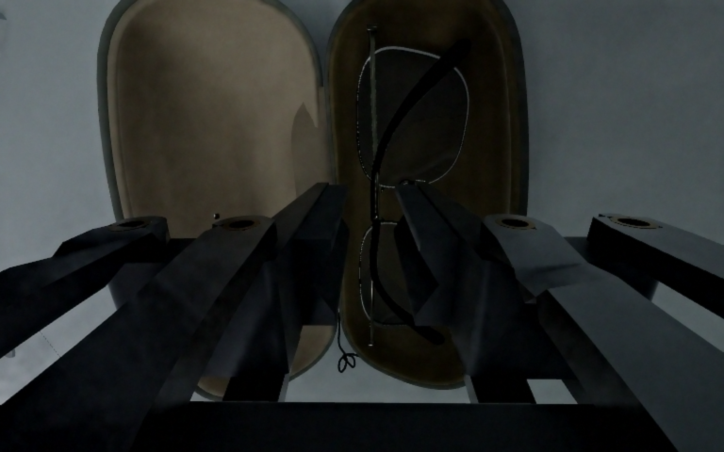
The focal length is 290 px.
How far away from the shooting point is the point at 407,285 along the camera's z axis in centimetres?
7.6

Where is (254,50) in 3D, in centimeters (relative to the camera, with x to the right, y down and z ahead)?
(-4.5, -7.3, 11.8)

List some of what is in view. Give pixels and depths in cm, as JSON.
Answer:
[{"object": "thin metal framed glasses", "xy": [405, 137], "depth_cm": 12.9}]

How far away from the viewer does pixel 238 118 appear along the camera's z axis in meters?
0.132

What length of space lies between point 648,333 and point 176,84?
141mm

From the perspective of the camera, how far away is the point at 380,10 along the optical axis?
10.8 centimetres

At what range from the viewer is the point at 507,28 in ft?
0.269

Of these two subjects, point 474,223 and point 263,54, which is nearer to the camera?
point 474,223

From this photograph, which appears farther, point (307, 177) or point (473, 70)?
point (307, 177)

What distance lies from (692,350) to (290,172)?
0.456ft

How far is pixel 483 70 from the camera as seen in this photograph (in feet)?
0.351

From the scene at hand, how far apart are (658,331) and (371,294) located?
0.376 ft

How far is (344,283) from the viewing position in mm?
147

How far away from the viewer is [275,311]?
49 mm

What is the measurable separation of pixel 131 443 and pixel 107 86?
10.5cm

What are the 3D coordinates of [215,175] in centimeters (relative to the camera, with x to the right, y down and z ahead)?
(-6.8, -2.3, 13.2)

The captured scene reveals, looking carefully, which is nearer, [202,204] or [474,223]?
[474,223]

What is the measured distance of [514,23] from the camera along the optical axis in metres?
0.081
